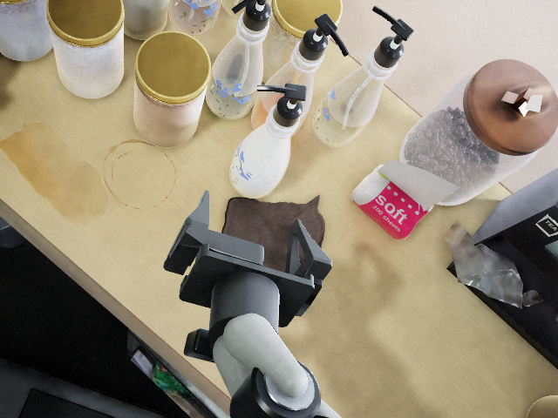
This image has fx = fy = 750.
Find the real distance, not the image one, between the clear pump bottle located at column 234, row 68 and the pinkish brown jar located at column 159, row 133. Measure in centimetres. A rough figure will do. Answer in JSON. -> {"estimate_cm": 14}
Estimate depth: the clear pump bottle located at column 234, row 68. Measure in centimetres. A rough figure will do. Answer in JSON. -> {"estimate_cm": 93}
Say whether the pink tissue pack located at column 404, row 185 sits closer to the lens than the spot at column 204, row 58 does. Answer in JSON. -> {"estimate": false}
